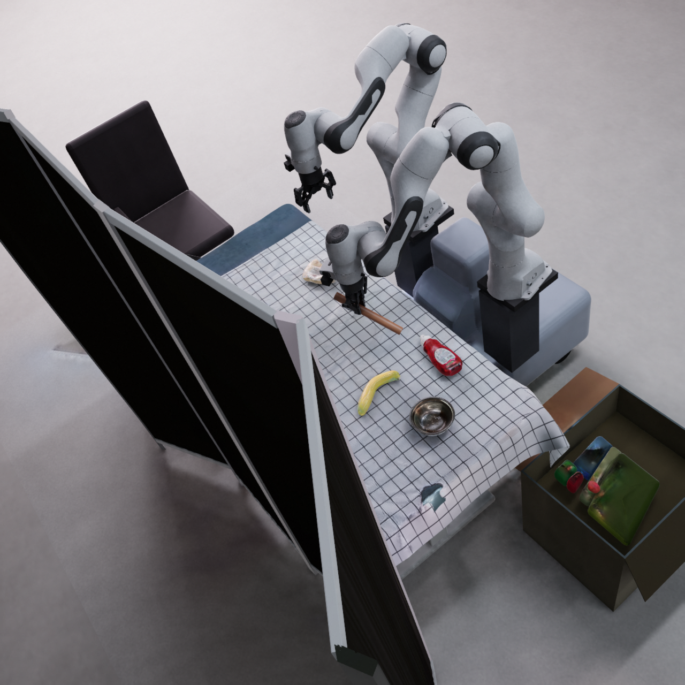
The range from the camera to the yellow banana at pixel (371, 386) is 229 centimeters.
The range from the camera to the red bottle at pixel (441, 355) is 229 centimeters.
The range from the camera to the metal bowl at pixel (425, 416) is 221 centimeters.
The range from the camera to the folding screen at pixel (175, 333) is 168 centimeters.
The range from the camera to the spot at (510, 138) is 196 centimeters.
